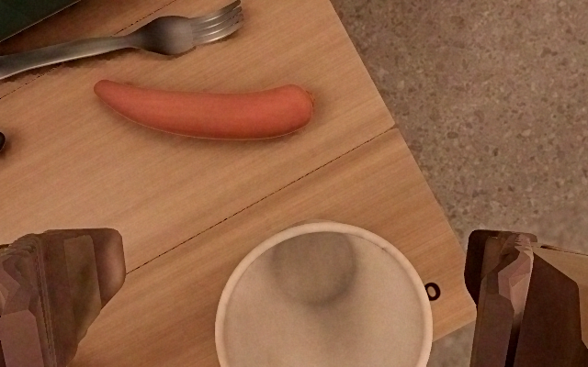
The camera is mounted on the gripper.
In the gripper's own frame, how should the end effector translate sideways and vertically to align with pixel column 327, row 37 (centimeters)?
It's 2.5 centimeters to the right and 9.2 centimeters up in the gripper's frame.
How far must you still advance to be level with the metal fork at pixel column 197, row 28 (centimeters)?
Close to 14.7 centimeters.
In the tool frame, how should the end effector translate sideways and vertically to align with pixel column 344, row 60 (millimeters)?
The alignment correction needed for pixel column 344, row 60 in the gripper's frame is 37 millimeters to the right and 77 millimeters up.
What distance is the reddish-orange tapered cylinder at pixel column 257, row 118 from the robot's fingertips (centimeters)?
Something like 11.5 centimeters.
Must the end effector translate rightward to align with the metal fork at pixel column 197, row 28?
No.
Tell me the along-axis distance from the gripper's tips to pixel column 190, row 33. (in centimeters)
Around 14.6 centimeters to go.
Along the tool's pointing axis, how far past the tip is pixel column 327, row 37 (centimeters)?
14.7 centimeters ahead.
